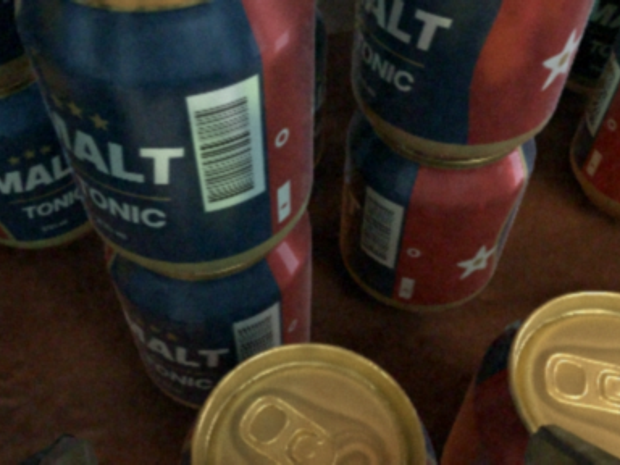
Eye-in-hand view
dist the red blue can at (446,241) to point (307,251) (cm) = 5.3
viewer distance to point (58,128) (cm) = 15.9
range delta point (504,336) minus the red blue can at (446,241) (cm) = -4.7
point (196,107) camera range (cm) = 14.0
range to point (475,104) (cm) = 19.4
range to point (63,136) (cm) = 16.0
